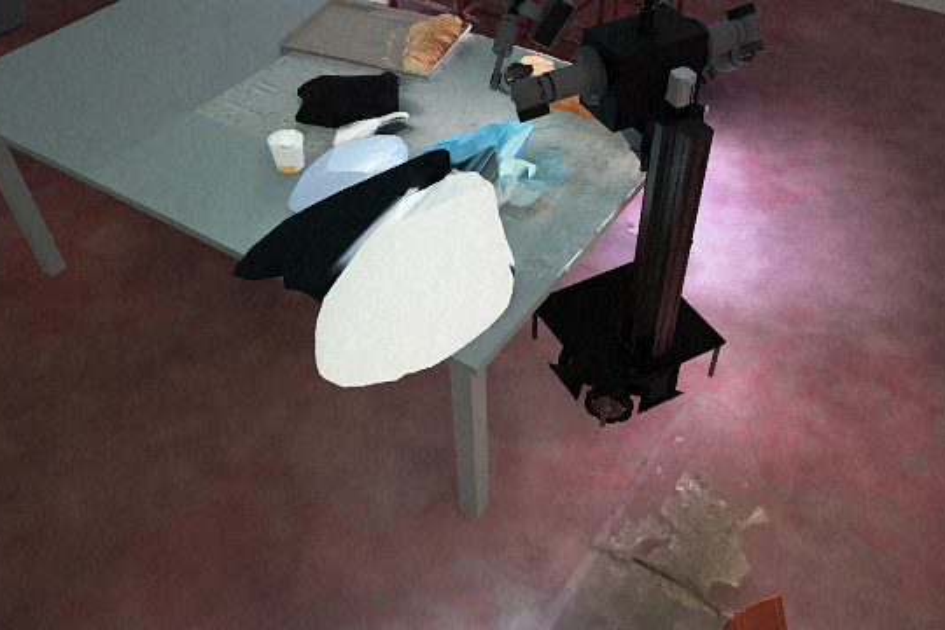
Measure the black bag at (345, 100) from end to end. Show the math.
Physical size ≈ 33.4 cm
Opposite edges: (301, 103), (398, 98)
Apparent size = √((398 − 301)² + (103 − 98)²) = 97 px
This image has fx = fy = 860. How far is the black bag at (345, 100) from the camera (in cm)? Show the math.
Depth = focal length × physical size ÷ apparent size = 860 × 33.4 ÷ 97 = 296.1 cm
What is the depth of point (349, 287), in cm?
218.4
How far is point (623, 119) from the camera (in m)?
2.36
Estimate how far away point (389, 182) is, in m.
2.35
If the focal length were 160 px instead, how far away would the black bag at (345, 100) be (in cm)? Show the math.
Depth = focal length × physical size ÷ apparent size = 160 × 33.4 ÷ 97 = 55.1 cm
